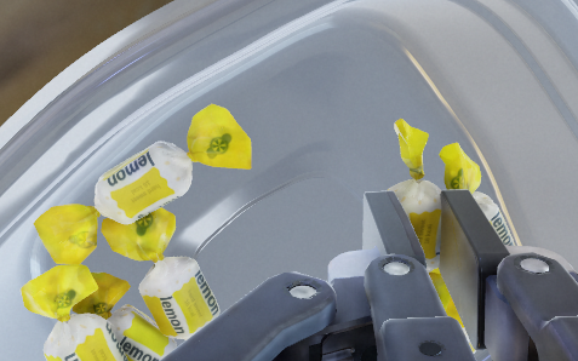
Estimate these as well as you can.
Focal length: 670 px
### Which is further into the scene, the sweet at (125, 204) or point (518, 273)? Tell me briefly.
The sweet at (125, 204), by depth.

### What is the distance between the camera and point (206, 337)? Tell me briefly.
0.106 meters or so.

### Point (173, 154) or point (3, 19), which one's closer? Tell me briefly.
Closer: point (173, 154)

